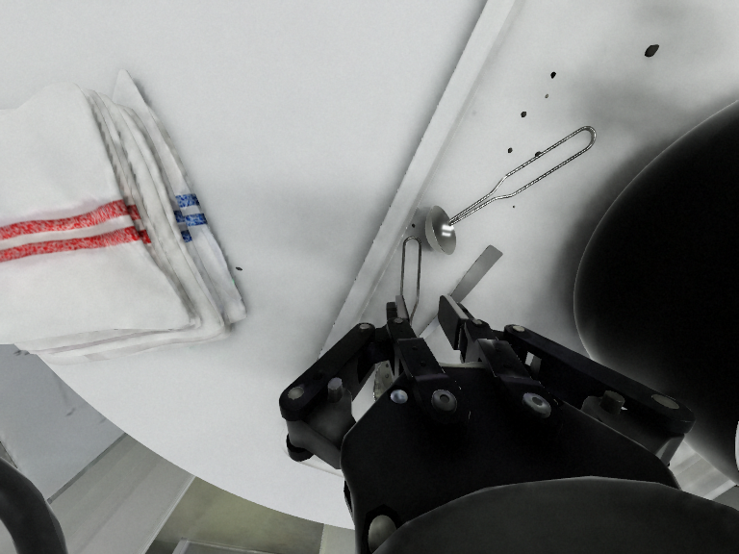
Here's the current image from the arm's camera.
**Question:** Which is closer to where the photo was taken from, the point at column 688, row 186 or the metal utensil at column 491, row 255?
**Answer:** The point at column 688, row 186.

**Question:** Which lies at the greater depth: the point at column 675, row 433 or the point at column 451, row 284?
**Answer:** The point at column 451, row 284.

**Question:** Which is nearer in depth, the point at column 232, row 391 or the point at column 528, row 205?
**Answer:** The point at column 528, row 205.

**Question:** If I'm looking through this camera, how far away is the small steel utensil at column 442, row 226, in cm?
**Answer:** 16.9 centimeters.

